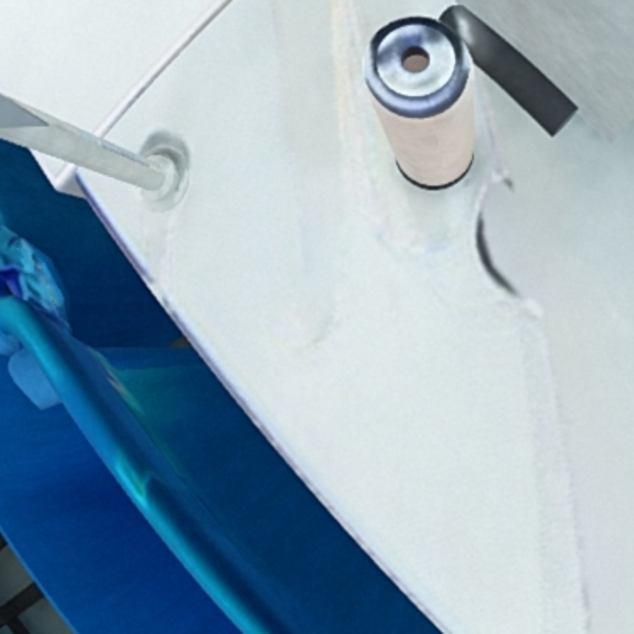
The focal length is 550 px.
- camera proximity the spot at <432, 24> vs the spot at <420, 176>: The spot at <432, 24>
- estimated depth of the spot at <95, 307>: 26 inches
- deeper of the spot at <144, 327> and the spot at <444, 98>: The spot at <144, 327>
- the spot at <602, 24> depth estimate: 6 inches
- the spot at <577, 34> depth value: 6 inches
